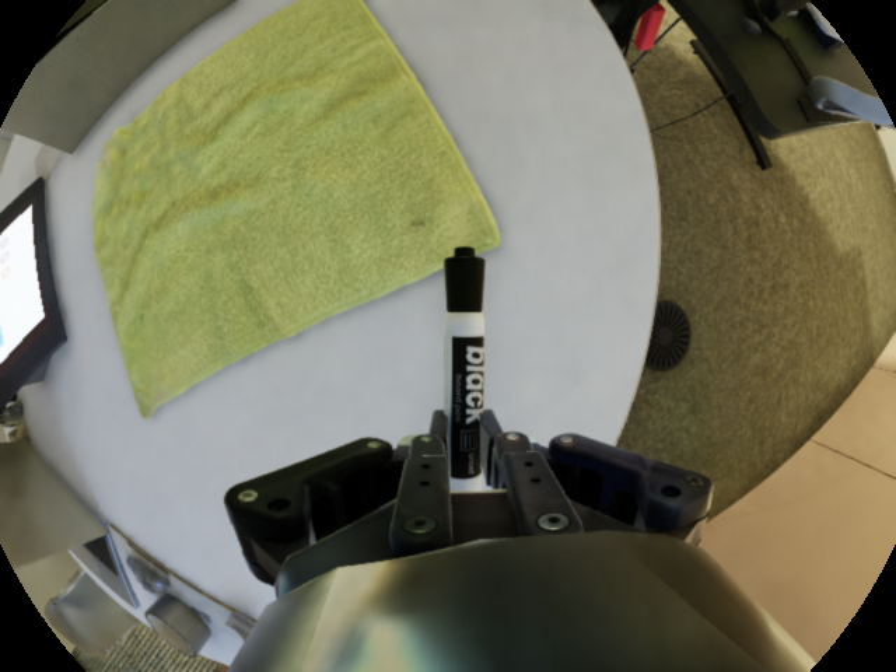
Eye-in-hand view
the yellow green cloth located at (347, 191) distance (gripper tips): 0.16 m.
